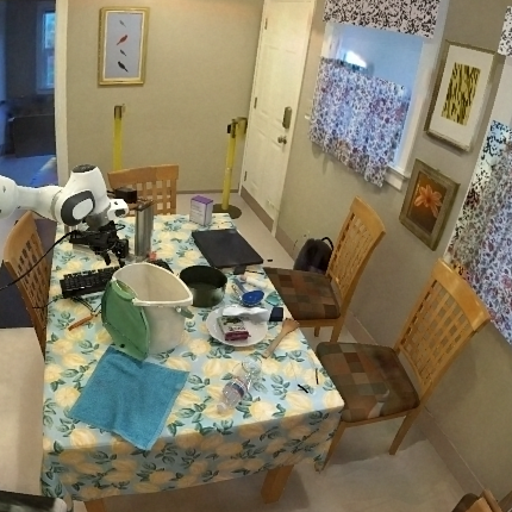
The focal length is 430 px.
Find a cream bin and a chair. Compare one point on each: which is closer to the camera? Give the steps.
Cream bin: pixel (147, 295), depth ≈ 151.2 cm
Chair: pixel (386, 397), depth ≈ 173.6 cm
Depths: 151.2 < 173.6
Closer to the camera: cream bin
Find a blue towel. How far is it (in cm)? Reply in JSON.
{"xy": [142, 399], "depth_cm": 122.6}
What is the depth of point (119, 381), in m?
1.267
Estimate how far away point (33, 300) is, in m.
1.601
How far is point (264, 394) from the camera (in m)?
1.300
